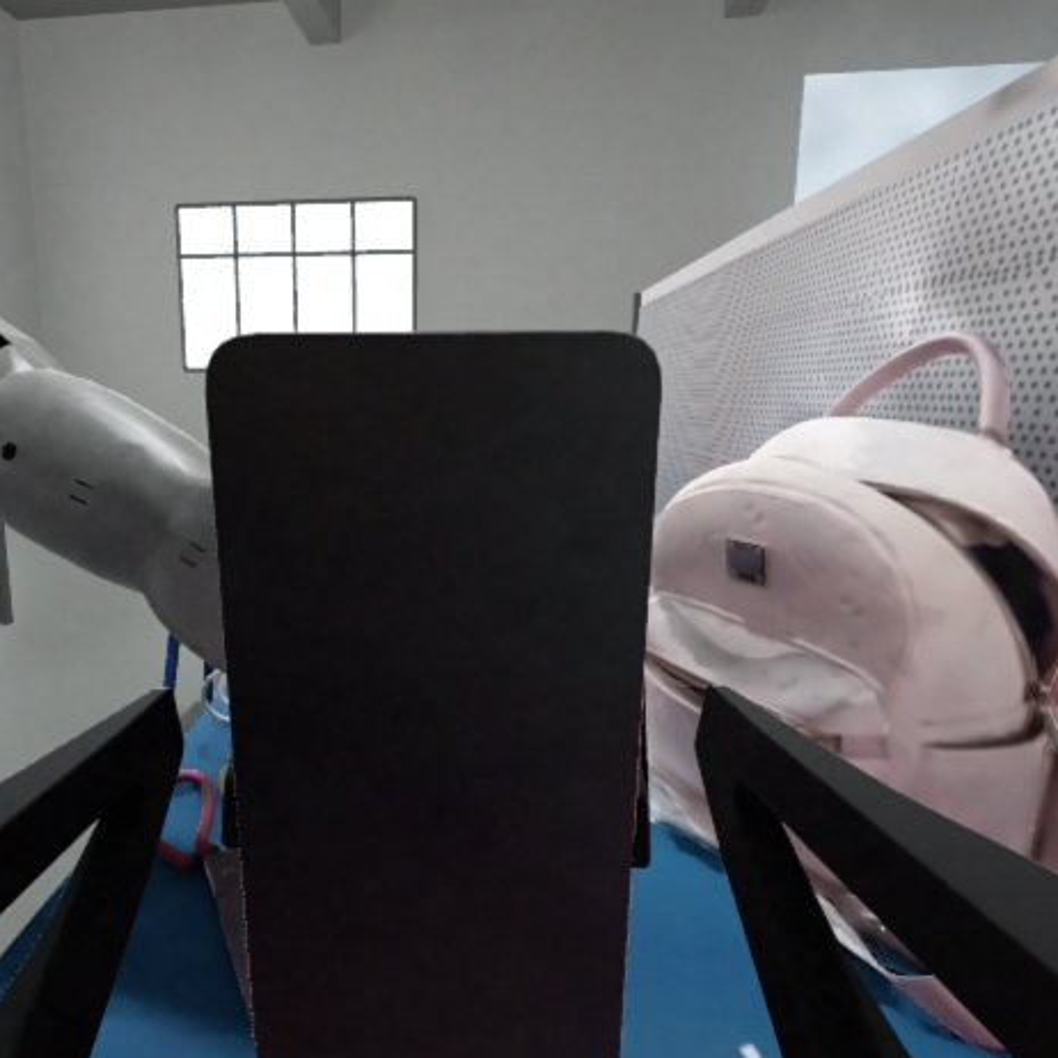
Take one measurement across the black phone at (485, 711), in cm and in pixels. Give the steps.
Real size ~ 7.8 cm
Edges: (229, 711), (641, 711)
Size in pixels = 641 - 229 = 412 px
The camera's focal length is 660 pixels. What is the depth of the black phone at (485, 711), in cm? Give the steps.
Depth = focal length * real size / size in pixels = 660 * 7.8 / 412 = 12.5 cm
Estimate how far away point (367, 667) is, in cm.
12.5
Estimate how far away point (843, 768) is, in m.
0.079
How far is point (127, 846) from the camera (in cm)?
9.7
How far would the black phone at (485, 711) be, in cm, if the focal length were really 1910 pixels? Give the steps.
Depth = focal length * real size / size in pixels = 1910 * 7.8 / 412 = 36.2 cm
